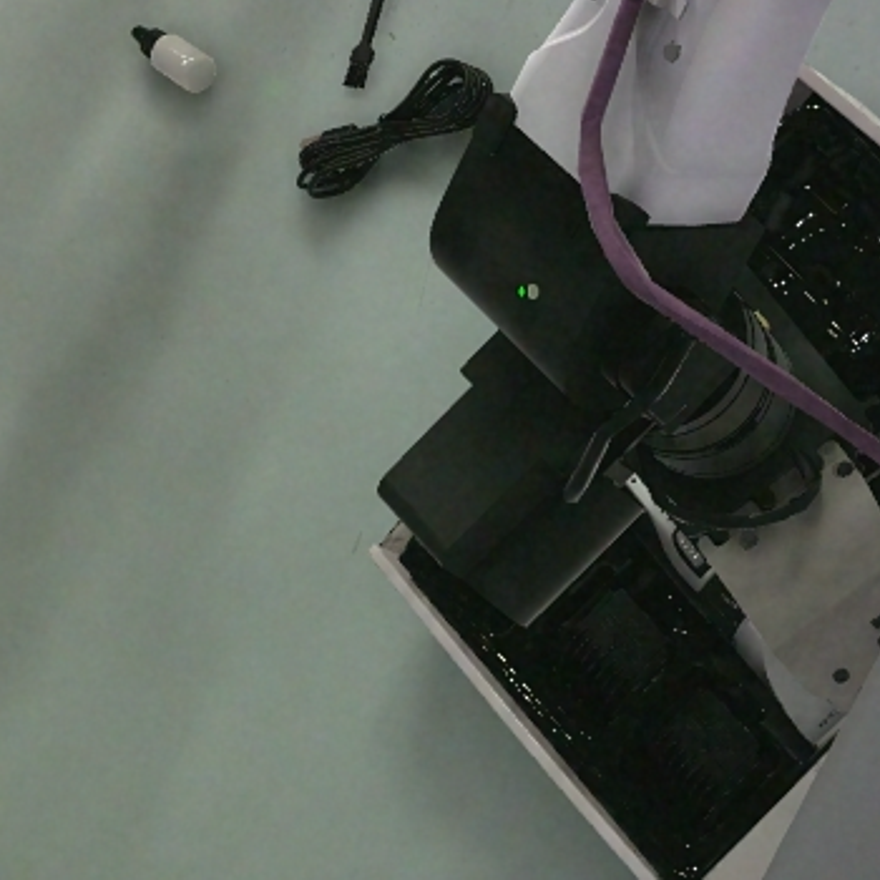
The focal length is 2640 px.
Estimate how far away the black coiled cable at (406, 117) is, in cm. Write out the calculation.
Real size ≈ 10.2 cm
Edge pixels: (299, 174), (489, 75)
Size in the image = √((489 - 299)² + (174 - 75)²) = 214 px
Distance from the camera = focal length · real size / size in the image = 2640 · 10.2 / 214 = 125.8 cm
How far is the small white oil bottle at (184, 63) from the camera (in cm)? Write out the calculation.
Real size ≈ 3.4 cm
Edge pixels: (156, 45), (211, 81)
Size in the image = √((211 - 156)² + (81 - 45)²) = 66 px
Distance from the camera = focal length · real size / size in the image = 2640 · 3.4 / 66 = 136.0 cm
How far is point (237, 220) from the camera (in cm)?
131.3
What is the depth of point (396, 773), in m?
1.179
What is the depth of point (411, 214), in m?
1.245
